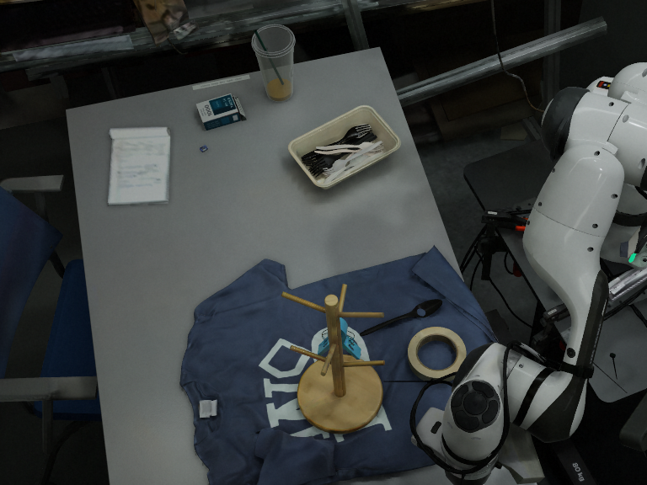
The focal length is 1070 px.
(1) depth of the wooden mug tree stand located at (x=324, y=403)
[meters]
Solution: 2.02 m
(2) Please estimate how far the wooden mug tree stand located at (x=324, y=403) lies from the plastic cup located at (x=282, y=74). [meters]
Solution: 0.79 m
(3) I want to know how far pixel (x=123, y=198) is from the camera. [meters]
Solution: 2.34 m
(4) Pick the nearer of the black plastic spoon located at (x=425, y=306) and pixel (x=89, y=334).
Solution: The black plastic spoon located at (x=425, y=306)
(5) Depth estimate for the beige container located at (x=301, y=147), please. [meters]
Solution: 2.36 m
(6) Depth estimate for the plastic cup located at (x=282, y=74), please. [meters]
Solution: 2.40 m
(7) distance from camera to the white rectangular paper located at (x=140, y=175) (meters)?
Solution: 2.37 m
